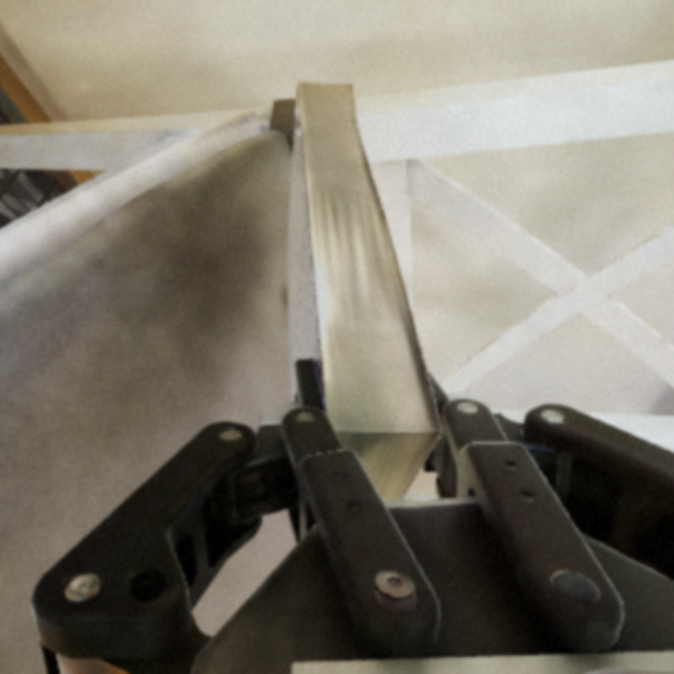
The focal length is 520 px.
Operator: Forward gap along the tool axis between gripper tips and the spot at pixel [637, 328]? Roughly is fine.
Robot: 26 cm.
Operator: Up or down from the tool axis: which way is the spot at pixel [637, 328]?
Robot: Down.
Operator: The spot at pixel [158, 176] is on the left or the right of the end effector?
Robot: Left.
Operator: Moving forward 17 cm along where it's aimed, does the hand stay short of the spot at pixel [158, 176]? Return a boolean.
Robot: False
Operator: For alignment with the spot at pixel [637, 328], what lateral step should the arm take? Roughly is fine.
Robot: 30 cm to the right.
